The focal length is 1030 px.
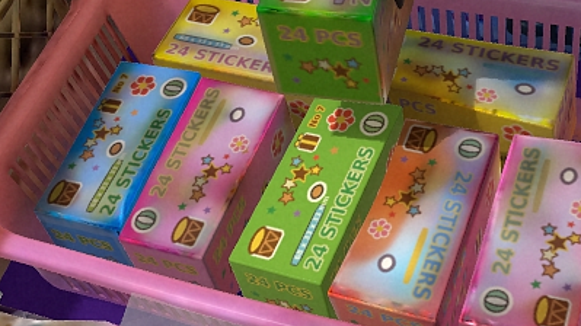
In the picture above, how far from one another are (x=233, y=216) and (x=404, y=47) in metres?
0.08

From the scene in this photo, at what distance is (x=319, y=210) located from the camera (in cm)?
30.2

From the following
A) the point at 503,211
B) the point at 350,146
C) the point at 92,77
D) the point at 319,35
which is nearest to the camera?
the point at 319,35

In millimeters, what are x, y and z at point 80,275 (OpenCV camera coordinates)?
(-59, 32, 290)

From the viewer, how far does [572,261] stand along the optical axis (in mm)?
276

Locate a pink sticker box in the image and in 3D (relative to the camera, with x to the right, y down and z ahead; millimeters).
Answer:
[539,227], at (69, 18, 284)

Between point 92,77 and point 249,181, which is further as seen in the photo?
point 92,77

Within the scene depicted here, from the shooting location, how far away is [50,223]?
0.32 m

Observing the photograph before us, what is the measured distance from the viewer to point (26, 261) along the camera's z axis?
11.71 inches

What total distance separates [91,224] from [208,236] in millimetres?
39

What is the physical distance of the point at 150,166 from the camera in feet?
1.06

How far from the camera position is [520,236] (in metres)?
0.28

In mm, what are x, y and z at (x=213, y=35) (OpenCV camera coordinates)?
(-26, -44, 355)

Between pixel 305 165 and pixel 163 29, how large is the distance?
10.5cm

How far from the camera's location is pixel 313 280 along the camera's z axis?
28.7cm

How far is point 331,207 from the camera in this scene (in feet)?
0.99

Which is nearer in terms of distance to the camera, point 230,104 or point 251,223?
point 251,223

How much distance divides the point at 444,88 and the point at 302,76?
0.197 feet
